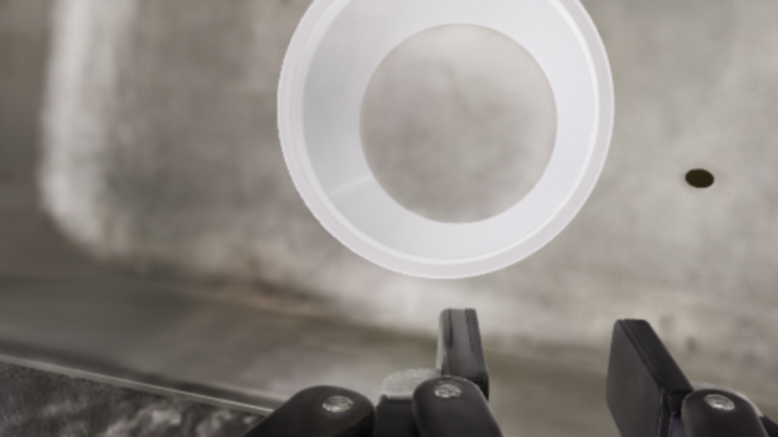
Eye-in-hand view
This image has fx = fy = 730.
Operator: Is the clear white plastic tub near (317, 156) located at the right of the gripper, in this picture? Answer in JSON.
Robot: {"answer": false}
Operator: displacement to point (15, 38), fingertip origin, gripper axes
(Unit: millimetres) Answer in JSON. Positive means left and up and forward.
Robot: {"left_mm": 191, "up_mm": 65, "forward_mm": 156}
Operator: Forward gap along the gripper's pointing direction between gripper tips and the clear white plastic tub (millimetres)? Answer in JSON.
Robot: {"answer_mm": 124}
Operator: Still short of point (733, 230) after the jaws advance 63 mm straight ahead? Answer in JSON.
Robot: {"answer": true}
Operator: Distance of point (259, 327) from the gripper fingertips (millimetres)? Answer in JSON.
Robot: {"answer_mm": 141}
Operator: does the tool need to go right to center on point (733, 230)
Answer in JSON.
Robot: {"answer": true}
